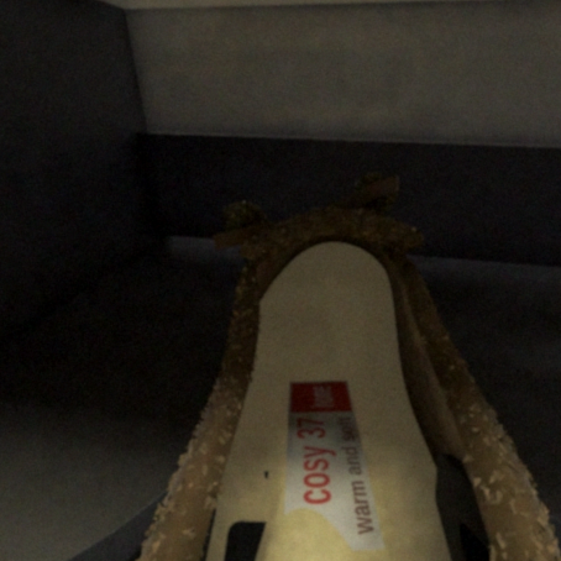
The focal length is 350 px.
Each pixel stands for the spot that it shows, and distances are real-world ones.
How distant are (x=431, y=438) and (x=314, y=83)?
0.823ft

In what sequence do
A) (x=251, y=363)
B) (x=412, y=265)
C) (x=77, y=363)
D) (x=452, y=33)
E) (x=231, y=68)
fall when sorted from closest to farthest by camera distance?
(x=251, y=363) → (x=412, y=265) → (x=77, y=363) → (x=452, y=33) → (x=231, y=68)

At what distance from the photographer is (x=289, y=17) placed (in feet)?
0.80

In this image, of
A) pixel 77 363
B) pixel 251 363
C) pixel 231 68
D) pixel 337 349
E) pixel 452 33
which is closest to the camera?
pixel 251 363

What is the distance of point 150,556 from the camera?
46mm

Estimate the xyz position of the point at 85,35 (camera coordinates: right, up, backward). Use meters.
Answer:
(-0.128, 0.165, -0.241)

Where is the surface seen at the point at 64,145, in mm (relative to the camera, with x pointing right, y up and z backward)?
(-137, 88, -237)

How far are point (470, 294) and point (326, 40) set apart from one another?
0.690ft

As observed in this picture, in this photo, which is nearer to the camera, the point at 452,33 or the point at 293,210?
the point at 452,33

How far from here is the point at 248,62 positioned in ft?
0.87

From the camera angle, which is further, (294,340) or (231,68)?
(231,68)

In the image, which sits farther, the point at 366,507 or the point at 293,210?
the point at 293,210

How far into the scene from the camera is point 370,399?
5.35 inches

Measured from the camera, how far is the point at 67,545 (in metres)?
0.12

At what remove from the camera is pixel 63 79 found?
0.754ft

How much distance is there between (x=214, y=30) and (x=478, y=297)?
10.87 inches

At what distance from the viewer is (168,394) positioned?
0.573 feet

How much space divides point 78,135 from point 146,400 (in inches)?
7.29

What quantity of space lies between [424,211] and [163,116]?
23.2cm

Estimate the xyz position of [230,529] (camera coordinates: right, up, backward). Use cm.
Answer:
(-1.3, -6.9, -10.2)

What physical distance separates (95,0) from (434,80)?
24.1 centimetres

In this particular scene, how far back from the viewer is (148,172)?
0.31 metres

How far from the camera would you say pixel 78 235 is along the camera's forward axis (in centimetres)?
25.6
